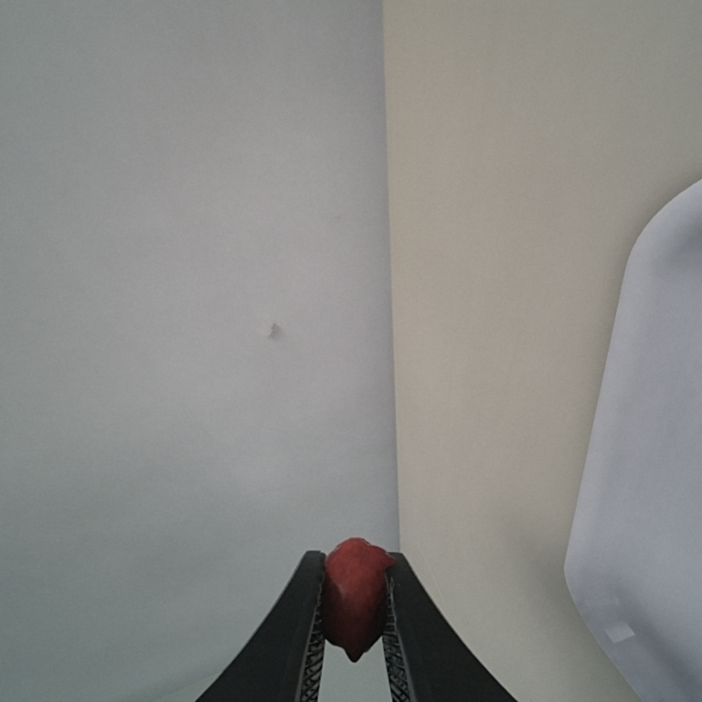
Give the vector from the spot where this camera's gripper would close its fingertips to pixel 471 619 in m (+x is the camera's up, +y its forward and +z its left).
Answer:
(-0.273, 0.334, -0.152)

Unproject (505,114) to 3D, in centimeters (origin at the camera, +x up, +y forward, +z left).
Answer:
(9.2, 13.1, -6.0)

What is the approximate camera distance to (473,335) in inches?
8.12

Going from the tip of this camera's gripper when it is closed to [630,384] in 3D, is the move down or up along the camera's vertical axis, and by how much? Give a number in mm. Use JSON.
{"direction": "up", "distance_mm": 58}

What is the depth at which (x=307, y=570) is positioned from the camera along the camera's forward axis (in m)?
0.084

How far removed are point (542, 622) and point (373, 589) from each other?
0.788 ft

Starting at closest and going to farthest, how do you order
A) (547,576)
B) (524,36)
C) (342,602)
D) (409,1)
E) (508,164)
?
(342,602) → (524,36) → (508,164) → (409,1) → (547,576)

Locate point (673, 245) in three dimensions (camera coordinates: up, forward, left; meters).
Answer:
(0.024, 0.076, -0.072)

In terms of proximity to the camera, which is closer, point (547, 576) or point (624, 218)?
point (624, 218)

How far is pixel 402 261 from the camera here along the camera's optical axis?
0.916 feet

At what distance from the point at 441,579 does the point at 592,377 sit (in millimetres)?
542

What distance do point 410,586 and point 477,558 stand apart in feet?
1.022

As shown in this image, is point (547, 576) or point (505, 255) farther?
point (547, 576)

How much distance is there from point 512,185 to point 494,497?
21.2 centimetres

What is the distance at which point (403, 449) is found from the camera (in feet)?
1.662

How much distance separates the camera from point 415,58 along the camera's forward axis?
0.576 feet

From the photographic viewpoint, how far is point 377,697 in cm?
126.5

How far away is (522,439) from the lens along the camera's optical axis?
18.9cm

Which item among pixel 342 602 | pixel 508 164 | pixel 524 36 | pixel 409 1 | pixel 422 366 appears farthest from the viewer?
pixel 422 366

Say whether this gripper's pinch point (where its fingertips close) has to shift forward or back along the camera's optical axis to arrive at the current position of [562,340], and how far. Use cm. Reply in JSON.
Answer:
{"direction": "forward", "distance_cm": 4.3}

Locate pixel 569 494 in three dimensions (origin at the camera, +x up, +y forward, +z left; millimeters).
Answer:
(-70, 164, -106)

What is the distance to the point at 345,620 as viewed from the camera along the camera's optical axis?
7.9cm

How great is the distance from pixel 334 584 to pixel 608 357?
0.324 ft

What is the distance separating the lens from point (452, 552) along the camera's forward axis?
0.414 metres

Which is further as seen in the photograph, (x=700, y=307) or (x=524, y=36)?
(x=524, y=36)

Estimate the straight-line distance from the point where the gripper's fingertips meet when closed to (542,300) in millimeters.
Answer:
129

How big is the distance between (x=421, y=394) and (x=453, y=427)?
6.1 cm
